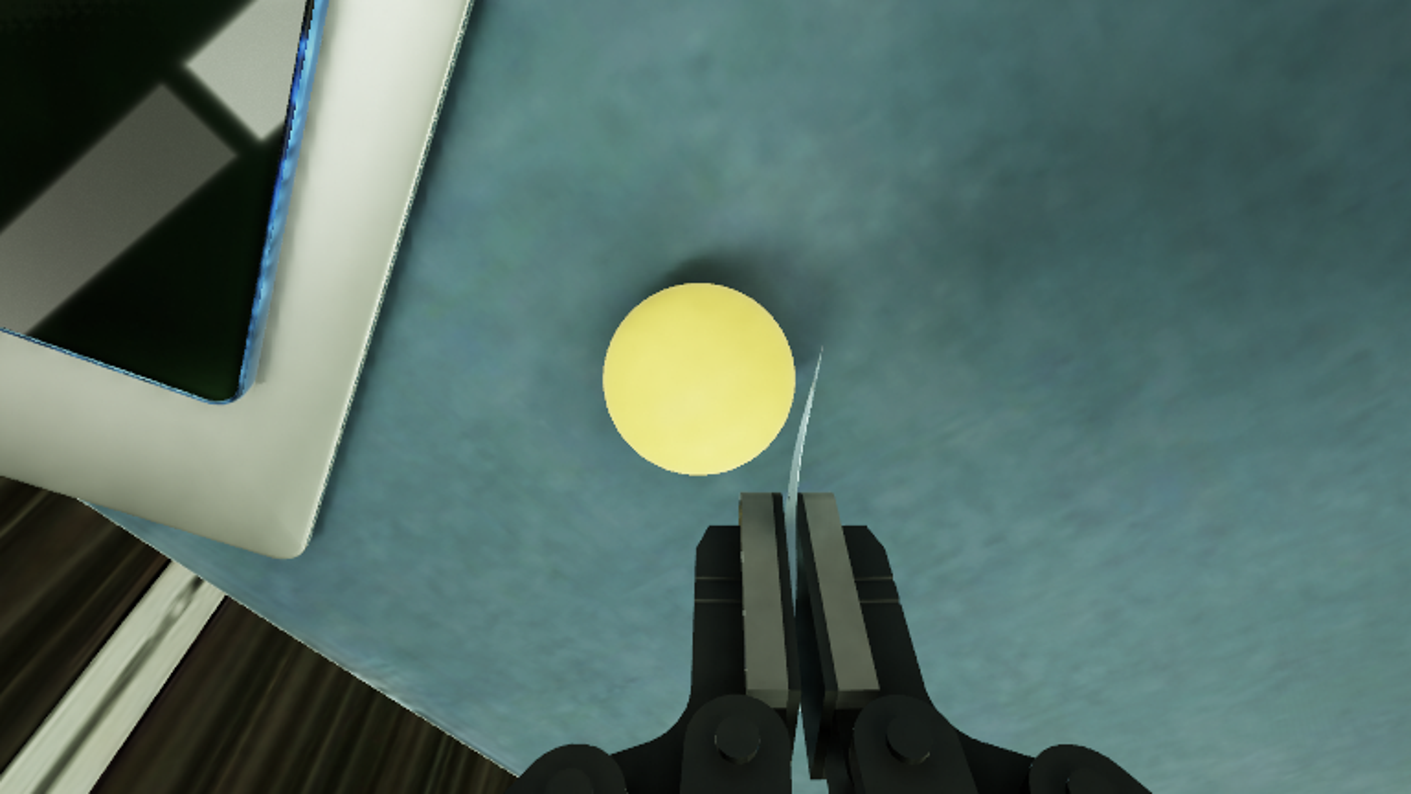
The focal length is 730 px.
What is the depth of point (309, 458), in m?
0.233
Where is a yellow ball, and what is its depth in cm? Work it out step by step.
Position in the image: (697, 359)
Opposite edges: (632, 312), (765, 446)
Apparent size = √((765 − 632)² + (446 − 312)²) = 189 px
True size ≈ 4.7 cm
Distance = focal length × true size ÷ apparent size = 730 × 4.7 ÷ 189 = 18.2 cm
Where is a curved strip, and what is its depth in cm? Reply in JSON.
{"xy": [787, 519], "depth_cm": 12.2}
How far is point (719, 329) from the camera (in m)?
0.172
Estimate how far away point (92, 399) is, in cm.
21.7
